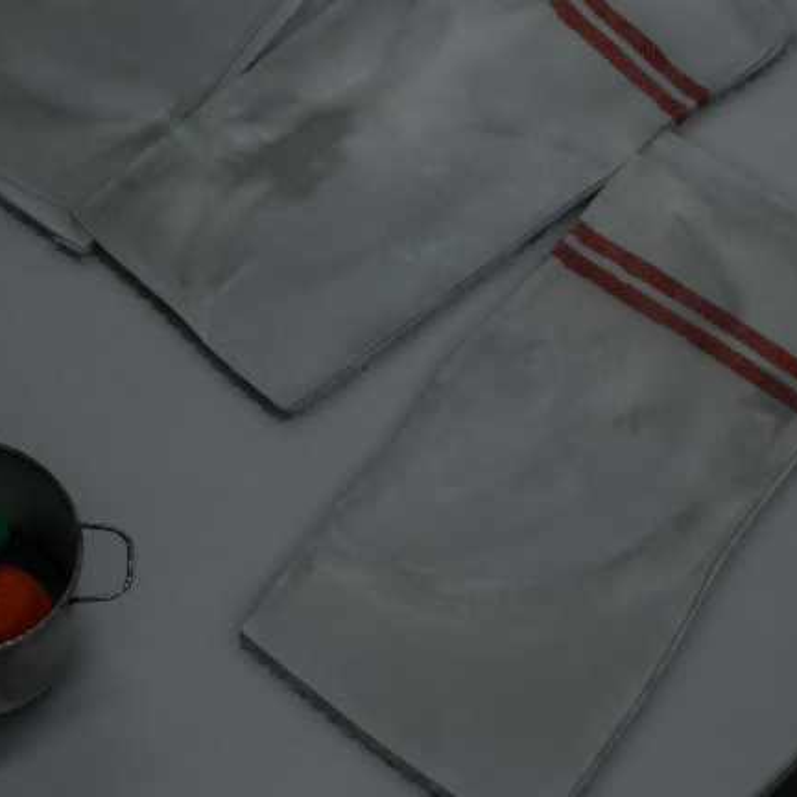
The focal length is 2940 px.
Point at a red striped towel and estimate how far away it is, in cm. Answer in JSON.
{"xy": [578, 517], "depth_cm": 123.1}
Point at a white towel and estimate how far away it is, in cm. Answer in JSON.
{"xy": [248, 231], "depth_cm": 128.5}
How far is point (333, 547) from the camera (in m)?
1.212
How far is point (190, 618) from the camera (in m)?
1.194
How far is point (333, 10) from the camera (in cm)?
134.8
